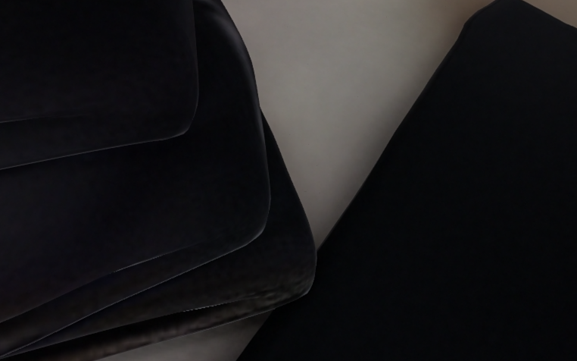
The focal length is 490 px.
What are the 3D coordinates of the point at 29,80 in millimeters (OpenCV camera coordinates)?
(-41, -16, 76)

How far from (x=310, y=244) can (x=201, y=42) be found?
0.057 meters

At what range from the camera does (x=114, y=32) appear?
82mm

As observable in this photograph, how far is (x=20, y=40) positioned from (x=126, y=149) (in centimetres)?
2.7

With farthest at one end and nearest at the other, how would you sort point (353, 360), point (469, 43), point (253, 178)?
1. point (469, 43)
2. point (353, 360)
3. point (253, 178)

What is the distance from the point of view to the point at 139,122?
0.089 metres

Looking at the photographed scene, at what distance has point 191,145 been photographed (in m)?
0.101

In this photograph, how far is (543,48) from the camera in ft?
1.023

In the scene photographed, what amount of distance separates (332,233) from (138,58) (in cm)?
9.4

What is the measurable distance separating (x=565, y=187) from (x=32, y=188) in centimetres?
20.3

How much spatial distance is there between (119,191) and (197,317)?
0.046 metres

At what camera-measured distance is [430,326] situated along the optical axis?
0.468 feet

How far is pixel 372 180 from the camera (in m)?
0.182

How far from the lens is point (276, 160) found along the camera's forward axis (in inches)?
5.20

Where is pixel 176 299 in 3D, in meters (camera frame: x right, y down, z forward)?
(-0.026, 0.027, 0.112)

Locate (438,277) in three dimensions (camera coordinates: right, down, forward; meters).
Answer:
(0.047, 0.030, 0.156)

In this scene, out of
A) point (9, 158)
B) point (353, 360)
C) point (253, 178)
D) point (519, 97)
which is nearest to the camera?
point (9, 158)

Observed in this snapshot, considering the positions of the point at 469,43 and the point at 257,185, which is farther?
the point at 469,43

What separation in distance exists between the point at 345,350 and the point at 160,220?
0.064 m

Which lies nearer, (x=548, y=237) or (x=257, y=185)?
(x=257, y=185)

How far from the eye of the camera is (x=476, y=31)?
0.986 ft

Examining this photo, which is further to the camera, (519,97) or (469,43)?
(469,43)

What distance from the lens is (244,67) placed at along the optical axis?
0.393 feet
